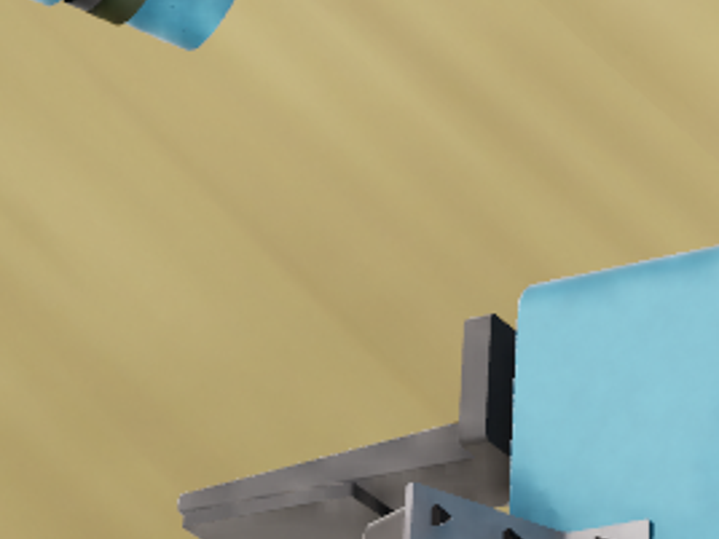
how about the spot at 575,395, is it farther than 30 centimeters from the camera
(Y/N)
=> Y
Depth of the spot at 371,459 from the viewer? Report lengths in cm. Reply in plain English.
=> Maybe 72.0 centimeters.
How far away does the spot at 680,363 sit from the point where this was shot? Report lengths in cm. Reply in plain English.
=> The spot at 680,363 sits about 67.7 centimeters away.
